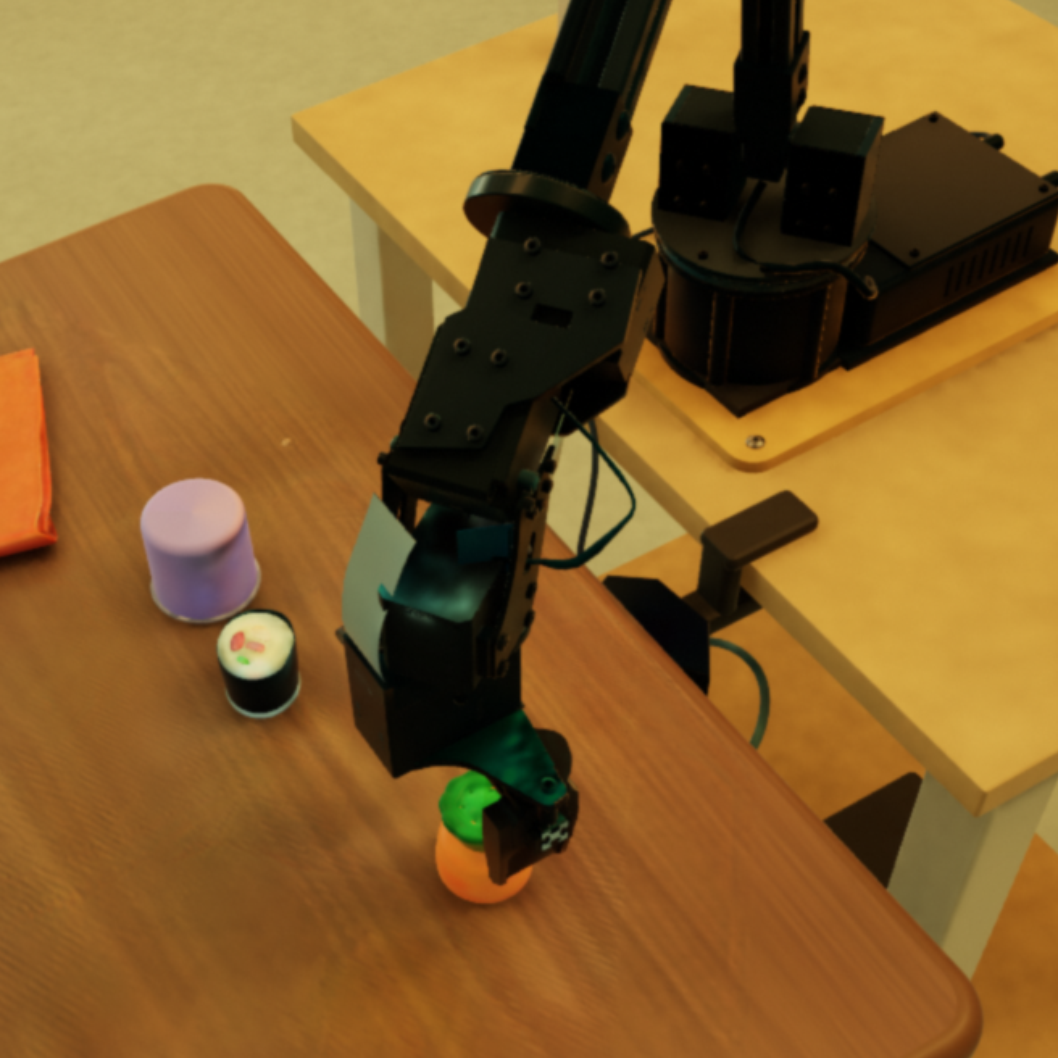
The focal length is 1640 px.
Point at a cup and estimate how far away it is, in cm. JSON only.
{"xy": [187, 583], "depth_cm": 70.0}
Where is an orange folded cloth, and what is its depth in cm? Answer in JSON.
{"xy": [5, 512], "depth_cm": 76.3}
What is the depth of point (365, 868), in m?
0.629
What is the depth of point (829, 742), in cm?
131.6
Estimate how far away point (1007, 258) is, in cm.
79.5
